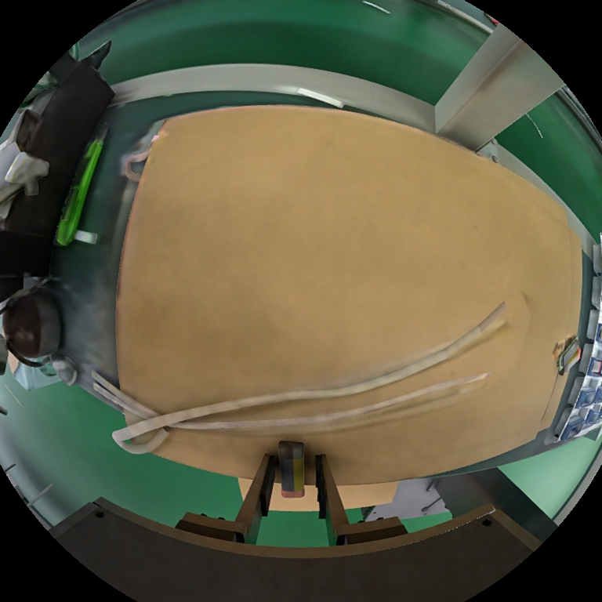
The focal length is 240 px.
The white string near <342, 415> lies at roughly 14.0 centimeters from the camera.
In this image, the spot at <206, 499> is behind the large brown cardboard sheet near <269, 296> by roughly 82.3 centimeters.
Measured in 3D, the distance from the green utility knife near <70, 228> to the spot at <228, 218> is 16.3 centimeters.
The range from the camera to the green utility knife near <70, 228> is 13.1 centimeters.
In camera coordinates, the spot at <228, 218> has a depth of 13.3 centimeters.
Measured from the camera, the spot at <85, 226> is 13.9 centimeters away.
